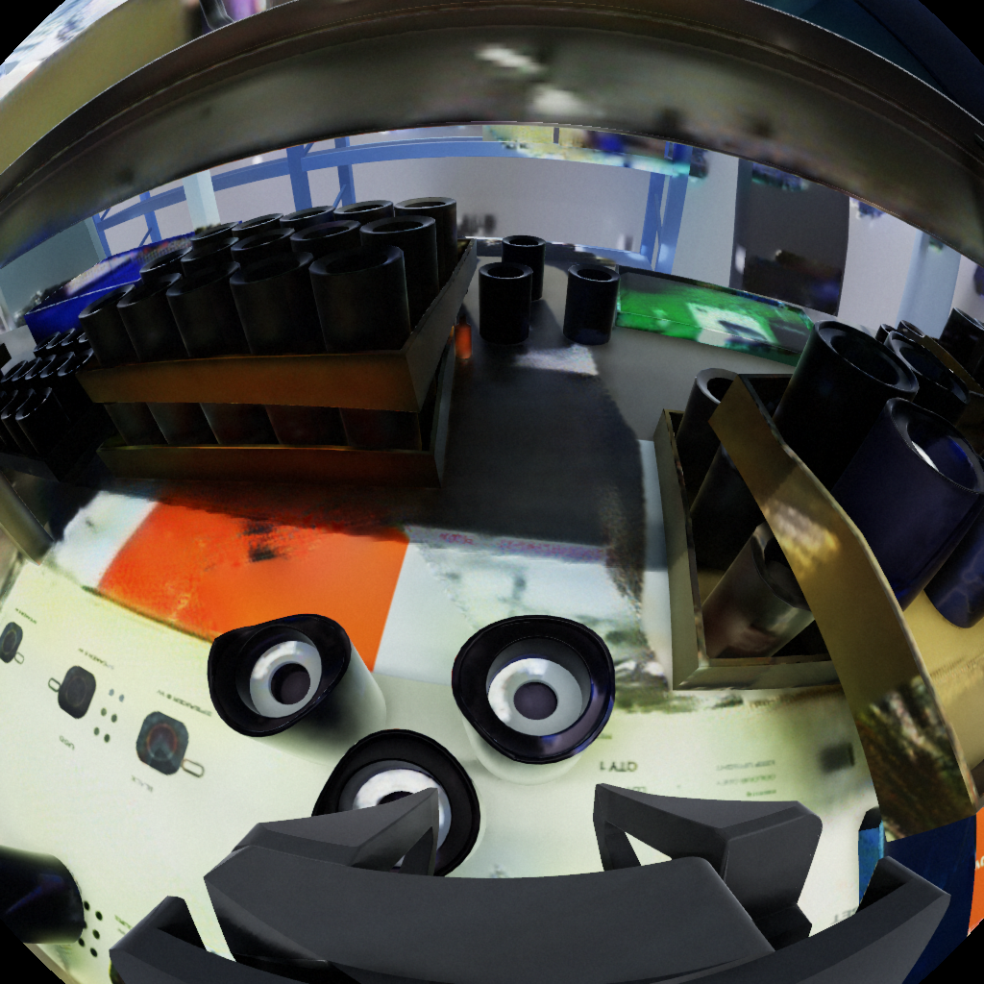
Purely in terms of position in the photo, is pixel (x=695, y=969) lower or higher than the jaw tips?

Lower.

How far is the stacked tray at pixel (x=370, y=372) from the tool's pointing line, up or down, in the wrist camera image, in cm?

Up by 23.1 cm.

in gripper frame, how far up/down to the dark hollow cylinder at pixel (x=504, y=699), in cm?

Down by 1.2 cm.

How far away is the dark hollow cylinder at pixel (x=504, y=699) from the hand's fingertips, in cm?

14.7 cm.

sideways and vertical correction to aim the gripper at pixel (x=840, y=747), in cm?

Right by 31.1 cm / down by 11.4 cm.

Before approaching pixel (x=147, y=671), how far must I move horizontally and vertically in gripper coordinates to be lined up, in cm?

Left by 34.6 cm / down by 5.0 cm.

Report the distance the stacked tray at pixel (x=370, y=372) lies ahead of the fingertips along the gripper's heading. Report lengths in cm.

22.2 cm.

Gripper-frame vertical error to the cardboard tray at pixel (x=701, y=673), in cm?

Down by 1.4 cm.

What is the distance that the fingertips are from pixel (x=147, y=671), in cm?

41.4 cm.

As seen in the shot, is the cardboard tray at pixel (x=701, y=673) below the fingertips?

No.

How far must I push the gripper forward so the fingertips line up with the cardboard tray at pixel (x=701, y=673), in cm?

18.2 cm.

